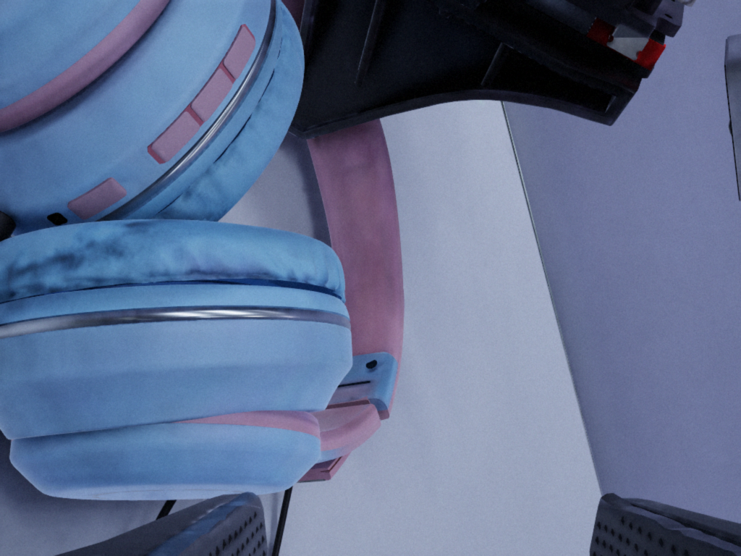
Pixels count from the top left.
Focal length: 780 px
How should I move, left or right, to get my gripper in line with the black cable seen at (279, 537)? For the black cable seen at (279, 537), it's left.
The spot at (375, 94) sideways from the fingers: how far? Estimate: 0.006 meters to the left.
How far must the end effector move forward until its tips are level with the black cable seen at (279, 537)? Estimated 0.092 meters.
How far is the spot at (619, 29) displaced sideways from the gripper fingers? 0.057 meters to the right, approximately.
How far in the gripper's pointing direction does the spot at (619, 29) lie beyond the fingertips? 0.136 meters more.
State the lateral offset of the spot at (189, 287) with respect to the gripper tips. Roughly 0.041 meters to the left for the spot at (189, 287).
